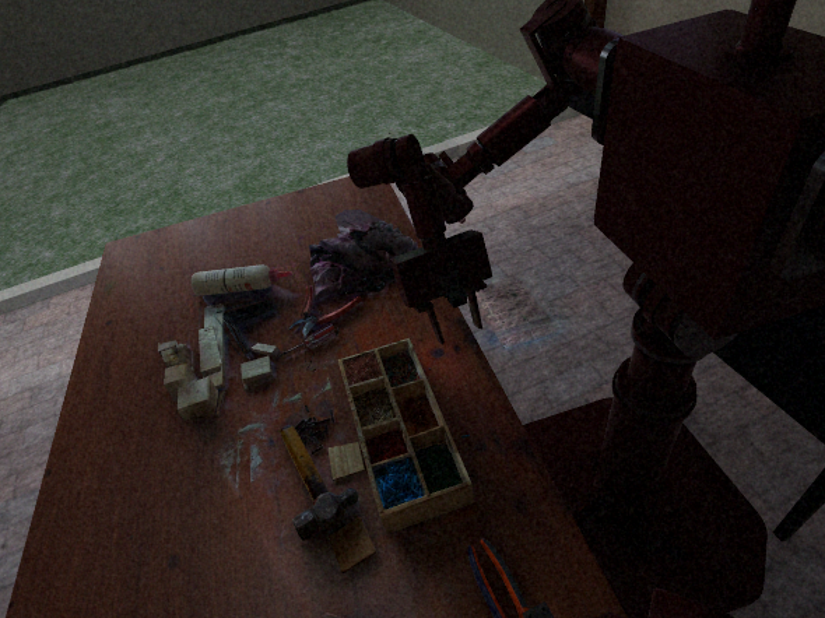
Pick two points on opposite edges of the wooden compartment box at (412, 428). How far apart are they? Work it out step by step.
True span ≈ 14.3 cm
Endpoints: (361, 447), (443, 418)
Span in pixels = √((443 − 361)² + (447 − 418)²) = 87 px
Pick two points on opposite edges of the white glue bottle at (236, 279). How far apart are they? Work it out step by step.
True span ≈ 18.9 cm
Endpoints: (191, 284), (268, 276)
Span in pixels = √((268 − 191)² + (284 − 276)²) = 77 px
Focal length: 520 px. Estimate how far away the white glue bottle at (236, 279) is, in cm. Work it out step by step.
Depth = focal length × true span ÷ span in pixels = 520 × 18.9 ÷ 77 = 127.6 cm
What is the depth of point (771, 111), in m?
0.492
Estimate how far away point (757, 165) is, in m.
0.525
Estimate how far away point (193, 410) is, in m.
1.000
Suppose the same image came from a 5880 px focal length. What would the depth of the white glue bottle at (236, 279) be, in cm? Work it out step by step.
Depth = focal length × true span ÷ span in pixels = 5880 × 18.9 ÷ 77 = 1443.3 cm
